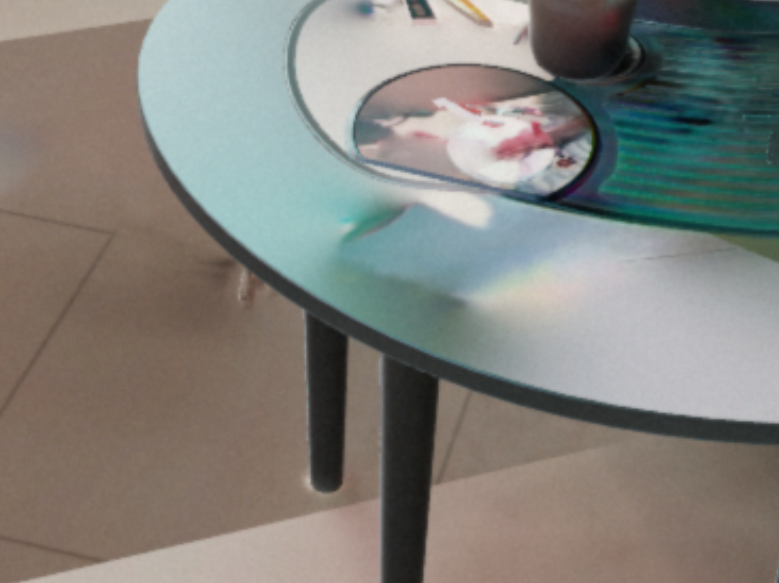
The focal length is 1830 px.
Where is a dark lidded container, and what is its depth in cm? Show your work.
Location: (558, 20)
Edges: (528, 10), (635, 10)
Apparent span = 635 − 528 = 107 px
True span ≈ 11.3 cm
Distance from the camera = focal length × true span / apparent span = 1830 × 11.3 / 107 = 193.3 cm
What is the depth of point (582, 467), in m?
2.445
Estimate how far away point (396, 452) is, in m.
1.929
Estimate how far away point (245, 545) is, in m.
2.317
